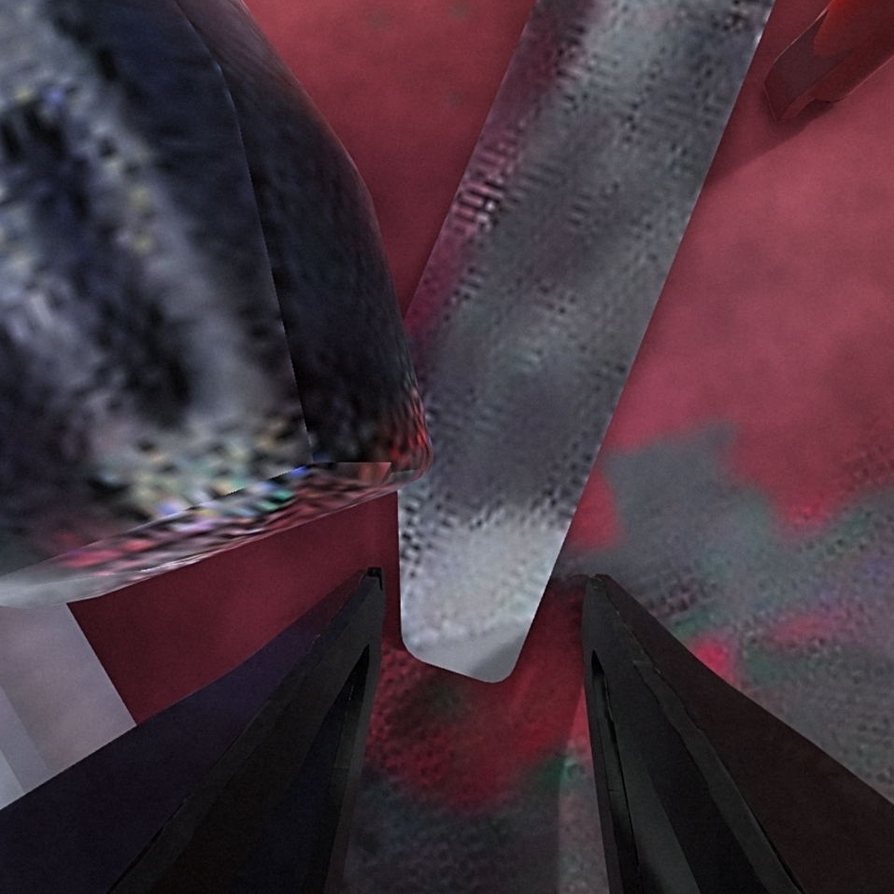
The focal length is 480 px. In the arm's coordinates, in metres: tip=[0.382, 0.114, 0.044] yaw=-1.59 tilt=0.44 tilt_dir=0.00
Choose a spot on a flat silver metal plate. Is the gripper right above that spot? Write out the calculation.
Flat silver metal plate: pixel (567, 202)
Going straight down, the gripper lands at: (482, 590)
Offset right in the image ≈ 0.014 m
Offset up in the image ≈ 0.076 m
Image right, in the arm's axes = (cos(yaw), sin(yaw)) = (cos(-1.59), sin(-1.59)) = (-0.019, -1.000)
Image up, in the arm's axes = (-sin(yaw), cos(yaw)) = (1.000, -0.019)
Move = offset right * image right + offset up * image up = 0.014 * (-0.019, -1.000) + 0.076 * (1.000, -0.019) = (0.076, -0.015) m
Target = tip + move = (0.382, 0.114) + (0.076, -0.015) = (0.458, 0.099) m
Distance to move = sqrt(0.076^2 + (-0.015)^2) = 0.077 m
Lined up (within 0.02 m)? 0.077 >= 0.02, so no
